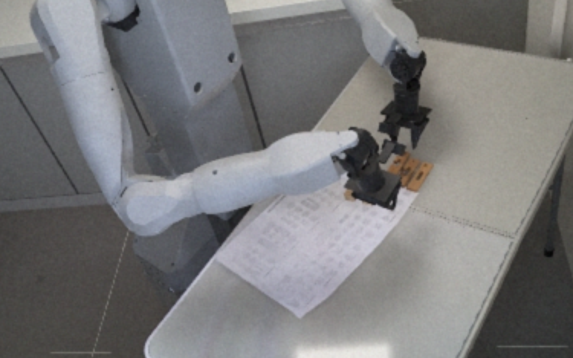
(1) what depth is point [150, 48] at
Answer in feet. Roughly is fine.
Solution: 5
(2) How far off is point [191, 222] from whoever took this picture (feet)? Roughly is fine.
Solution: 7
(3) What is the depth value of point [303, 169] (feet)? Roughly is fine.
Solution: 4
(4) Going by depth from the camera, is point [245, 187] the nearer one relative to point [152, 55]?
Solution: Yes.
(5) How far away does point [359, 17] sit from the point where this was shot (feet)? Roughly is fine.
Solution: 5
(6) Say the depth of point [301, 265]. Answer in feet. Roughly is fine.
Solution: 5
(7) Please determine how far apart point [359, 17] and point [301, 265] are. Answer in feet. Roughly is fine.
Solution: 2
